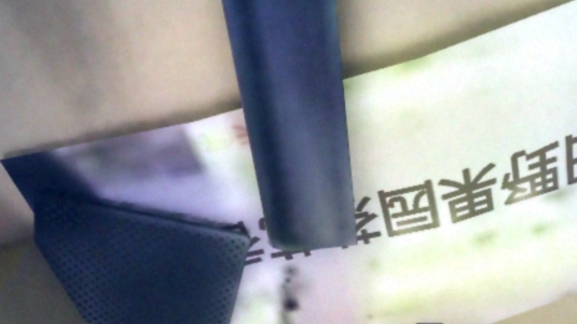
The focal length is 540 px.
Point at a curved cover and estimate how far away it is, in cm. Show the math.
Position in the image: (310, 111)
Endpoints: (240, 100), (343, 88)
Span in the image = √((343 - 240)² + (100 - 88)²) = 104 px
Actual span ≈ 2.2 cm
Depth = focal length · actual span / span in the image = 540 · 2.2 / 104 = 11.4 cm
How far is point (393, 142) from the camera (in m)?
0.126
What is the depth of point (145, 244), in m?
0.138
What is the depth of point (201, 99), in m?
0.122
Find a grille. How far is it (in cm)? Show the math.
Position in the image: (186, 274)
Endpoints: (52, 270), (234, 307)
Span in the image = √((234 - 52)² + (307 - 270)²) = 186 px
Actual span ≈ 4.9 cm
Depth = focal length · actual span / span in the image = 540 · 4.9 / 186 = 14.2 cm
